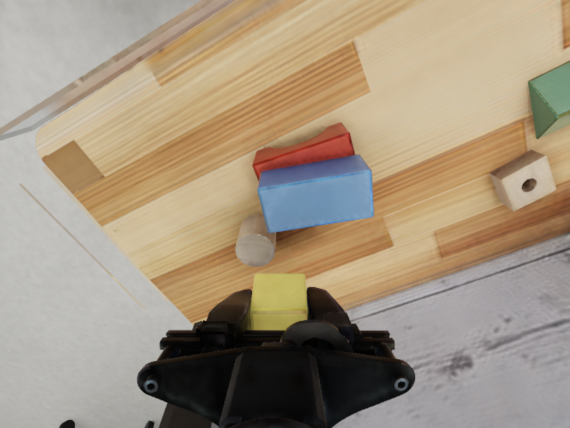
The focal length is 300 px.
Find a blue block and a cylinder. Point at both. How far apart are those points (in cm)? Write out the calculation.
Blue block: at (351, 199), depth: about 15.9 cm
Cylinder: at (255, 242), depth: about 20.7 cm
Gap in the image plane: about 6.3 cm
Depth gap = 20.7 - 15.9 = 4.8 cm
Total distance = sqrt(gap in the image plane^2 + depth gap^2) = sqrt(6.3^2 + 4.8^2) = 7.9 cm
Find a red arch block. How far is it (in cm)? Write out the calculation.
Position in the image: (317, 148)
Edges: (252, 165), (350, 137)
Apparent span = sqrt((350 - 252)^2 + (165 - 137)^2) = 102 px
Actual span: about 6.0 cm
Distance = focal length * actual span / apparent span = 300 * 6.0 / 102 = 17.6 cm
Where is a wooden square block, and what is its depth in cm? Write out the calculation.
Position in the image: (535, 184)
Edges: (513, 159), (534, 200)
Apparent span = sqrt((534 - 513)^2 + (200 - 159)^2) = 46 px
Actual span: about 3.2 cm
Distance = focal length * actual span / apparent span = 300 * 3.2 / 46 = 20.9 cm
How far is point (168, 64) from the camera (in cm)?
18.1
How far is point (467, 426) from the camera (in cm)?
17.0
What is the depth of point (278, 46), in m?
0.177
